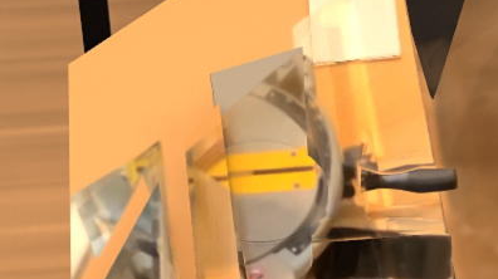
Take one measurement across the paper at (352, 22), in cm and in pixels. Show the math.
Physical span ≈ 11.8 cm
Edge pixels: (310, 26), (396, 18)
Span in the image = √((396 - 310)² + (26 - 18)²) = 86 px
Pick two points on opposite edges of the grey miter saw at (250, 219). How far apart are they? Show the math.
Physical span ≈ 16.4 cm
Edge pixels: (192, 225), (326, 212)
Span in the image = √((326 - 192)² + (225 - 212)²) = 135 px
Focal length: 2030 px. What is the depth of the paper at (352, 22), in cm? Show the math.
Depth = focal length × physical span / span in the image = 2030 × 11.8 / 86 = 278.5 cm
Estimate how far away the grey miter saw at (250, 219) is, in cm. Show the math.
Depth = focal length × physical span / span in the image = 2030 × 16.4 / 135 = 246.6 cm
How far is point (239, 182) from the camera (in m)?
2.475
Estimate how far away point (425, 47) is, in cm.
296.9
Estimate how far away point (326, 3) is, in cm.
281.0
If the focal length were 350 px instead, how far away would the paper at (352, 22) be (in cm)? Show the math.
Depth = focal length × physical span / span in the image = 350 × 11.8 / 86 = 48.0 cm
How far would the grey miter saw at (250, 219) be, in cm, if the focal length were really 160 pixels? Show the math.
Depth = focal length × physical span / span in the image = 160 × 16.4 / 135 = 19.4 cm
